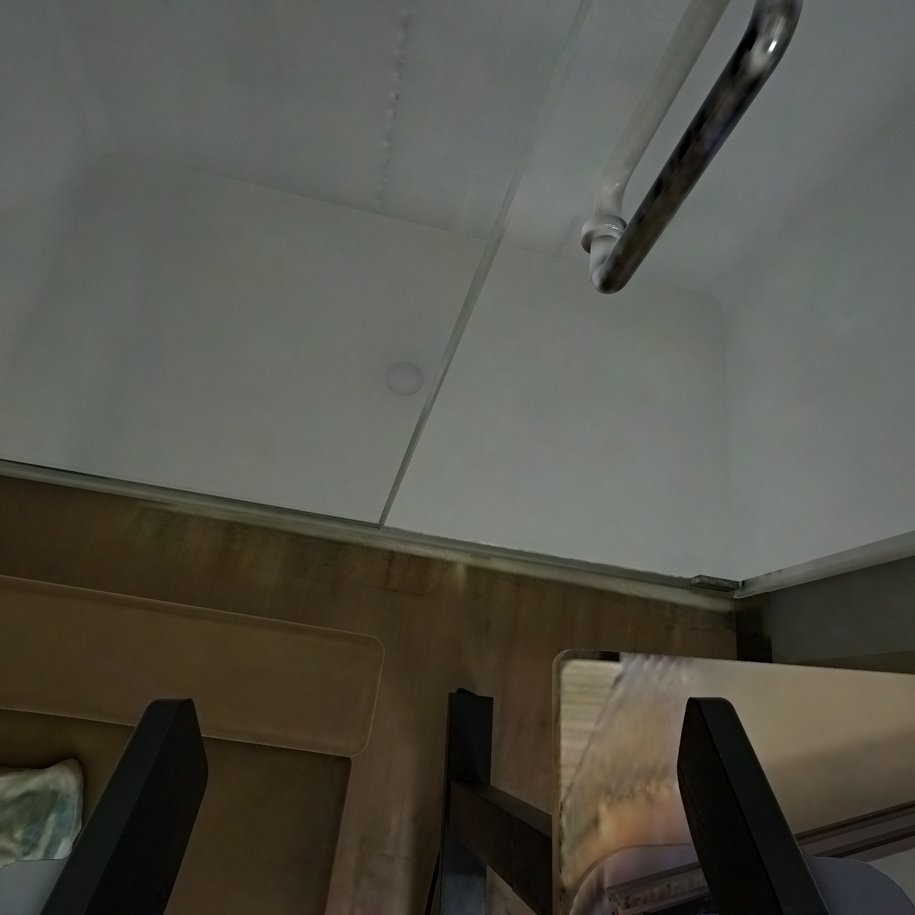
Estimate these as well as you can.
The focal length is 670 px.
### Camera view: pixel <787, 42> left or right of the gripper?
Right

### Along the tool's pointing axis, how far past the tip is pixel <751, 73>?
Roughly 26.4 cm

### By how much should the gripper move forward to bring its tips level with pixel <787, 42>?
Roughly 26.0 cm

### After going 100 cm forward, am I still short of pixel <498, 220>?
No

